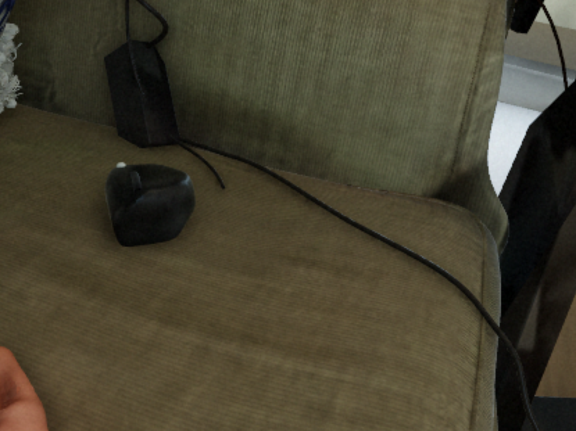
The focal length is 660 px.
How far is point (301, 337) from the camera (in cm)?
42.9
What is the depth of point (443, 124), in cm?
62.3
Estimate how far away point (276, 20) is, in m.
0.66
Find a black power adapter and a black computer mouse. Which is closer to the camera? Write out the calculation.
Black power adapter: pixel (157, 115), depth: about 68.0 cm
Black computer mouse: pixel (156, 187), depth: about 50.0 cm
Comparison: 50.0 < 68.0
Answer: black computer mouse
